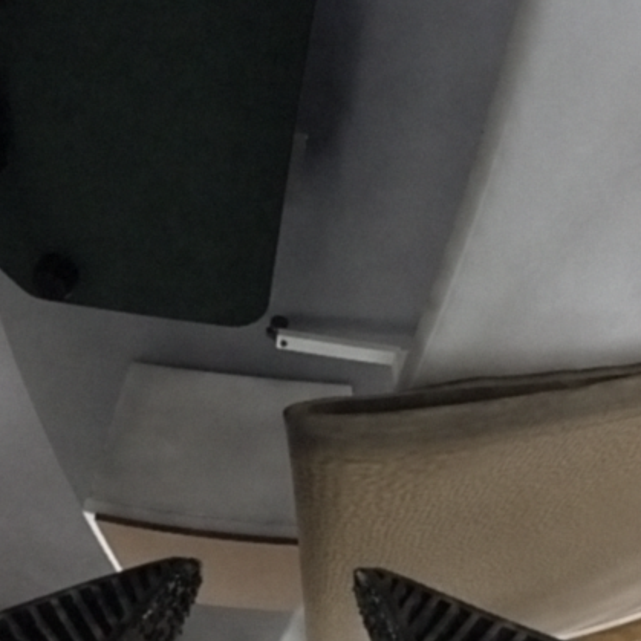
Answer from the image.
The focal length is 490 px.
Prompt: Gripper-to-spot at pixel (499, 349) alignment offset, please. Use millimetres. Reply in plain English.
Response: It needs 36 millimetres to the right and 38 millimetres up.

Prompt: How deep is the spot at pixel (499, 349) relative to the fingertips, in the gripper's pointing direction? Use millimetres. Reply in plain English.
Response: About 6 millimetres, forward only.

Prompt: Please say whether the spot at pixel (513, 355) lies to the right of the robot's hand.
Response: Yes.

Prompt: Along the gripper's pointing direction, how far is the fingertip plane from the spot at pixel (513, 355)? Use millimetres. Reply in plain English.
Response: That'd be 7 millimetres.

